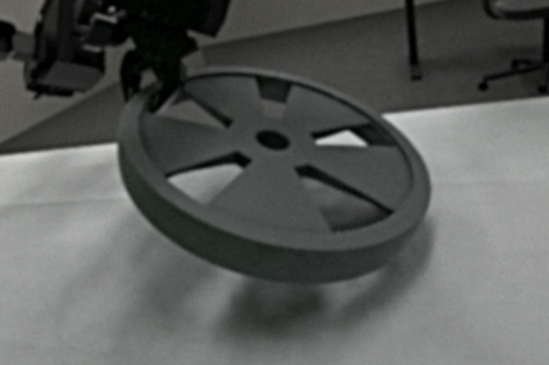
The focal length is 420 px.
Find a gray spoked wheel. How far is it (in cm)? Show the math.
Pixel: (270, 192)
Edge pixels: (118, 138), (425, 214)
Span in the image = √((425 - 118)² + (214 - 138)²) = 316 px
Actual span ≈ 25.4 cm
Distance = focal length · actual span / span in the image = 420 · 25.4 / 316 = 33.8 cm
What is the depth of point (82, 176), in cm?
69.9
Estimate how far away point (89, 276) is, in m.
0.43
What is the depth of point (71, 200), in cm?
61.8
